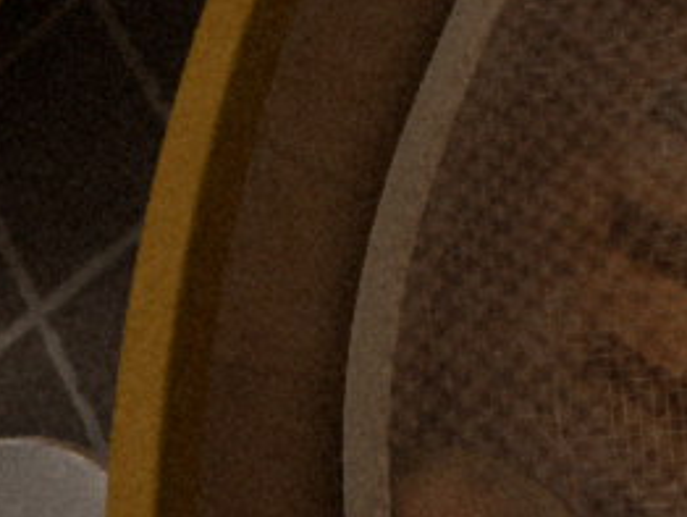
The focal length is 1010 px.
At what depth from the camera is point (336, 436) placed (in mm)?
113

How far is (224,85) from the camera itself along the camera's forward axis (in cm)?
8.9

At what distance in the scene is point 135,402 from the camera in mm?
87

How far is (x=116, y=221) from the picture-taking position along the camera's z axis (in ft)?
0.593

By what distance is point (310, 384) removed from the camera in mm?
107

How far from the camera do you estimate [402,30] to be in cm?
11.1

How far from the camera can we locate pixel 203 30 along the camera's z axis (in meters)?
0.091

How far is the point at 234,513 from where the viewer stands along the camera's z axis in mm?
94

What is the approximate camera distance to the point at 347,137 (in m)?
0.108
